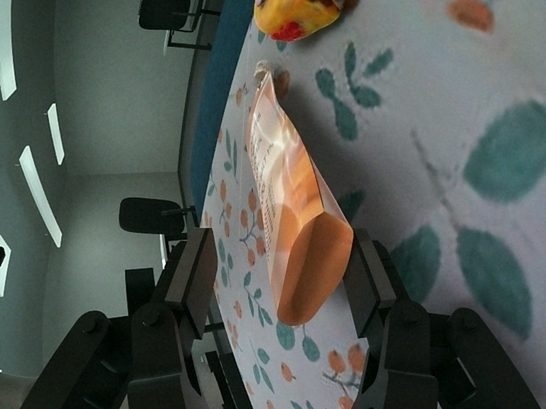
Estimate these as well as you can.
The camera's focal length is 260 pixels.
Relative to the camera, is the point at (303, 89) farther off than the orange pouch near (306, 239)? Yes
Straight-line distance, the point at (235, 151) to the point at (490, 80)? Tell me briefly. The distance is about 266 millimetres.
Give the 3D distance separating the orange pouch near (306, 239) and the point at (335, 312). Tell me briefly. It's about 86 millimetres.
I'm trying to tell which is farther from the camera, the point at (335, 312) or the point at (490, 80). Tell me briefly. The point at (335, 312) is further away.
Which object lies further away from the lens, the point at (235, 151) or the point at (346, 353)? Tell me briefly. The point at (235, 151) is deeper.
